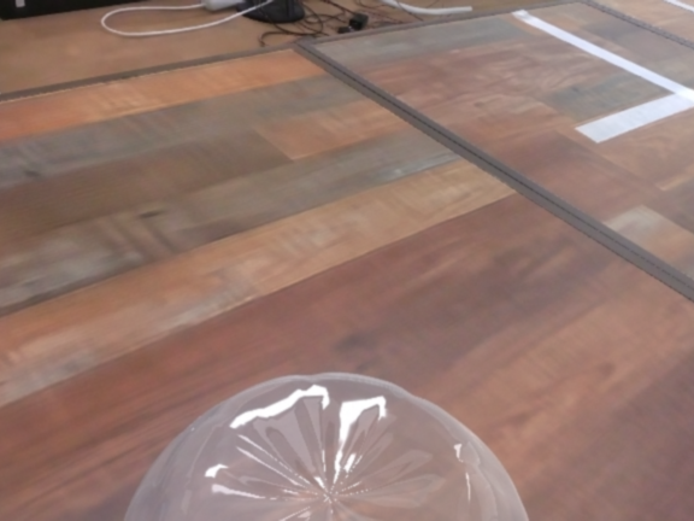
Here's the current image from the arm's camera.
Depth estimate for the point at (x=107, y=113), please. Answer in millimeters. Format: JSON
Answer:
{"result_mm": 504}
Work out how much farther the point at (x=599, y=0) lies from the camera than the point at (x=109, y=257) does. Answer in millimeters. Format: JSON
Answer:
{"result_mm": 548}
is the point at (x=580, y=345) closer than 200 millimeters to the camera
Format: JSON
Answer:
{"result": false}
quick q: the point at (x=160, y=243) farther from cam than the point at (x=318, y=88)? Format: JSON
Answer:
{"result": false}
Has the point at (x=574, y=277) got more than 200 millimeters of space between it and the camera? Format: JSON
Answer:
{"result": true}
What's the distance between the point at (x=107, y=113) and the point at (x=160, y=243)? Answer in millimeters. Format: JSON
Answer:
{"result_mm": 158}
